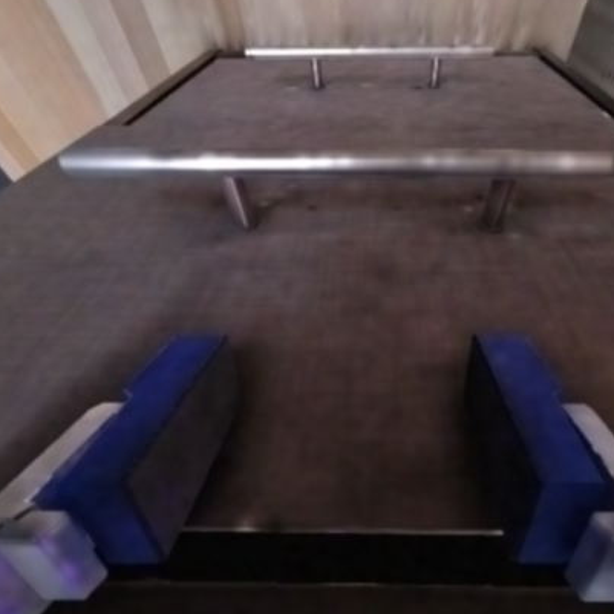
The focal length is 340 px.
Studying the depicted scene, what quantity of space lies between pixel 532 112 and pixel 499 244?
0.567ft

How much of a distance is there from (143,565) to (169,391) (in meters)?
0.285

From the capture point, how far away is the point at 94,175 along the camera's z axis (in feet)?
0.435

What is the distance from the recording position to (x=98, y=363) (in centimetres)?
10.7

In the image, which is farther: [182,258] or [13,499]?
[182,258]

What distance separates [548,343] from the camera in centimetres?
8.4

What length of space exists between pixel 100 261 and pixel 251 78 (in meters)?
0.258

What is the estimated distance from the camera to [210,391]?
0.076 meters

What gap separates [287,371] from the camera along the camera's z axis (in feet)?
0.310

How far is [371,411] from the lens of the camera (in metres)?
0.083

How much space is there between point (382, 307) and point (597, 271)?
0.249 ft

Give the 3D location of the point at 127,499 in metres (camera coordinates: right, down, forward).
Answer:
(-0.023, 0.026, 0.056)

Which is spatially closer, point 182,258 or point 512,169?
point 512,169

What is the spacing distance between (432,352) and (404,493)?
35 millimetres

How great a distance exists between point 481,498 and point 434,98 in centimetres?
27.4

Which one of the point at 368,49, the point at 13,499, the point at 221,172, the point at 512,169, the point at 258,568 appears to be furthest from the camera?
the point at 258,568

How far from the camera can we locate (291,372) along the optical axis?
9.4cm

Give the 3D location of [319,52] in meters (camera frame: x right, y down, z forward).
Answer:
(0.014, -0.200, 0.255)

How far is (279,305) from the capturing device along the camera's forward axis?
0.110 metres

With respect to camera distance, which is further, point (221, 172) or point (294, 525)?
point (221, 172)

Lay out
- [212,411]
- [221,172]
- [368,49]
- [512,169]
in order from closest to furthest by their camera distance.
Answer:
[212,411] → [512,169] → [221,172] → [368,49]

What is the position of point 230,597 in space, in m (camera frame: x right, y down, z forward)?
(-0.013, 0.058, 0.078)

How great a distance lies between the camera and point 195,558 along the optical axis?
1.053 ft
